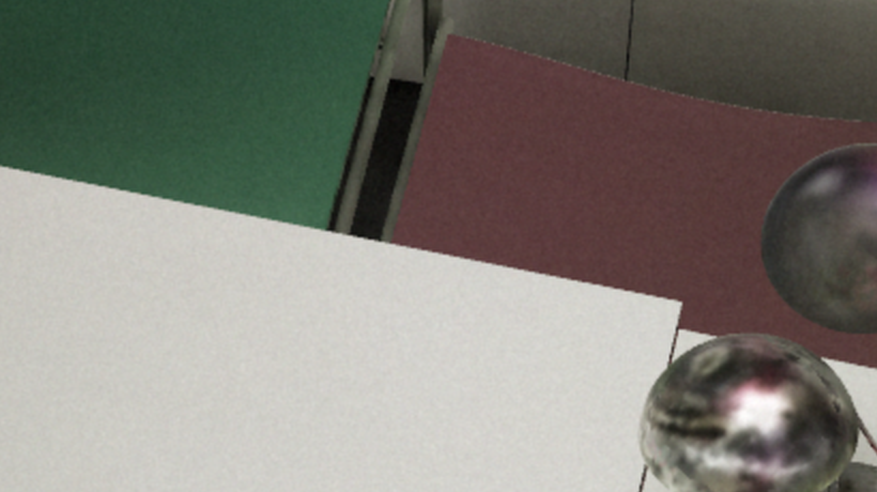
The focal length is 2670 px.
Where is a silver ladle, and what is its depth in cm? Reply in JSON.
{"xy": [766, 411], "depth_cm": 104.6}
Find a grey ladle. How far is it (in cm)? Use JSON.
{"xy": [837, 229], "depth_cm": 112.8}
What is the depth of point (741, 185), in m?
1.879
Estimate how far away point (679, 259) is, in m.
1.819
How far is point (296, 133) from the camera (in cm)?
185.2
